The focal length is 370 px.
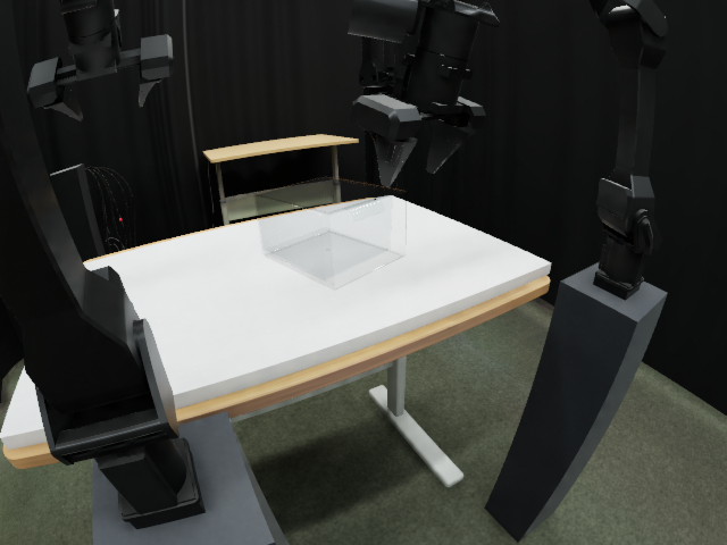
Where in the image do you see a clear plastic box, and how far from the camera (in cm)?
(318,231), 47.6 cm

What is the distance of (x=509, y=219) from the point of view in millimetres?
1753

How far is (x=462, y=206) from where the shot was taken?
6.917 ft

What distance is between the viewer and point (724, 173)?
2.447ft

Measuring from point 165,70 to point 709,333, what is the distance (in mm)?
1617

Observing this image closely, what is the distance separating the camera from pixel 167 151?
186.5 cm

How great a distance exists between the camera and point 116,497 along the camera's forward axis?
0.684ft

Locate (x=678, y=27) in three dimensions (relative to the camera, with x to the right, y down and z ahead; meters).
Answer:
(1.042, -0.809, 0.702)

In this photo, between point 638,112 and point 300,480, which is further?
point 300,480

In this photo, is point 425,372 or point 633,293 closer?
point 633,293

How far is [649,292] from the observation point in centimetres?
45.6

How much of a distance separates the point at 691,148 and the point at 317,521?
5.241 feet

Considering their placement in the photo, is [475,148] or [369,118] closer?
[369,118]

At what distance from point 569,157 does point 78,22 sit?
1.59 meters

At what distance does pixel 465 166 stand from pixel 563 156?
709 mm

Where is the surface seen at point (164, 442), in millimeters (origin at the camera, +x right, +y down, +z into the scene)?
(-129, 110, 198)

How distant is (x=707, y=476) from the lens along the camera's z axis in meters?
0.69

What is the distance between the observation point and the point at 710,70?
0.66 metres
